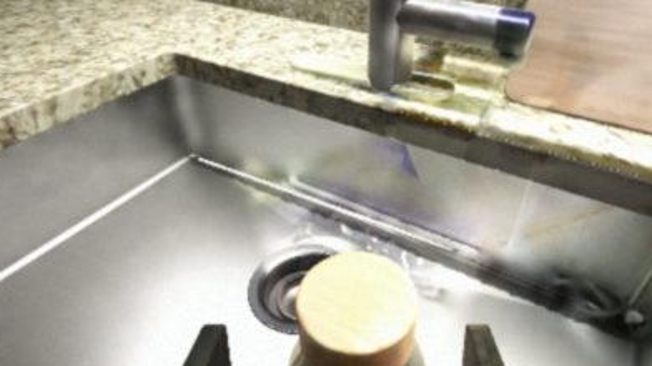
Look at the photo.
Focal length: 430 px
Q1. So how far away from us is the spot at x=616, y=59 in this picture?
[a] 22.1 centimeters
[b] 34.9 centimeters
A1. b

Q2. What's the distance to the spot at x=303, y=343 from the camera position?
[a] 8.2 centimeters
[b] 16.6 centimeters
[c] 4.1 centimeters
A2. b

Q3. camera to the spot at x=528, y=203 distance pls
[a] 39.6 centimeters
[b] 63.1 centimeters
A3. a

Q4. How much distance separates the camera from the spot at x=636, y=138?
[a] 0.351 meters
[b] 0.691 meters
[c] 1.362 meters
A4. a

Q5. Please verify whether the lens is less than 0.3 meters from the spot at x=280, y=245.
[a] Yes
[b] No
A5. b

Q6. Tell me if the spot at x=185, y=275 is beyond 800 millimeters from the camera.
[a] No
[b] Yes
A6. a

